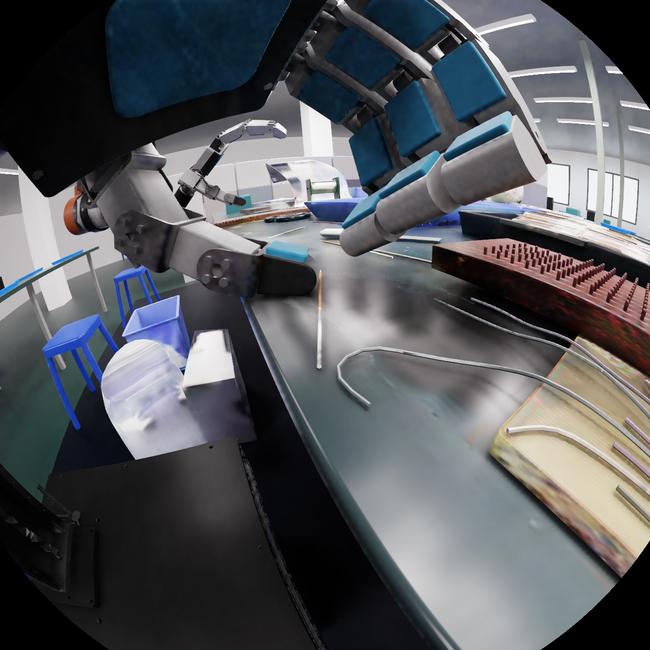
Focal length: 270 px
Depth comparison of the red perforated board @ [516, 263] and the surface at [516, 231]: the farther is the surface at [516, 231].
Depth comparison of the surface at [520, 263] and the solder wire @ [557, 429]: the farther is the surface at [520, 263].
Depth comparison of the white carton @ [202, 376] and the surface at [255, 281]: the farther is the white carton @ [202, 376].
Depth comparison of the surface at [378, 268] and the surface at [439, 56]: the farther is the surface at [378, 268].
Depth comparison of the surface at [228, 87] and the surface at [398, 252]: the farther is the surface at [398, 252].
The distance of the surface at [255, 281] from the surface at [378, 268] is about 73 mm.
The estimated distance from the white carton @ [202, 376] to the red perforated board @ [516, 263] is 880 mm.
